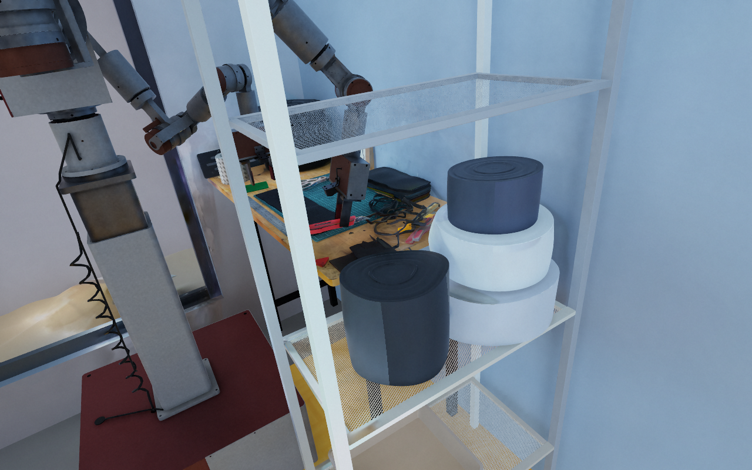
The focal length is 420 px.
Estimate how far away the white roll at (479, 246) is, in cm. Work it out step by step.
True size ≈ 23.9 cm
Edge pixels: (429, 246), (552, 248)
Size in the image = √((552 − 429)² + (248 − 246)²) = 123 px
Distance = focal length × true size ÷ size in the image = 420 × 23.9 ÷ 123 = 81.6 cm
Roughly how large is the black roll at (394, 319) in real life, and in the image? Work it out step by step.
True size ≈ 25.2 cm
Edge pixels: (393, 251), (395, 385)
Size in the image = √((395 − 393)² + (385 − 251)²) = 134 px
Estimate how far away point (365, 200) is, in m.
1.26
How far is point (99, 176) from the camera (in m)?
0.94
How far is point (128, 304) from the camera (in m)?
1.06
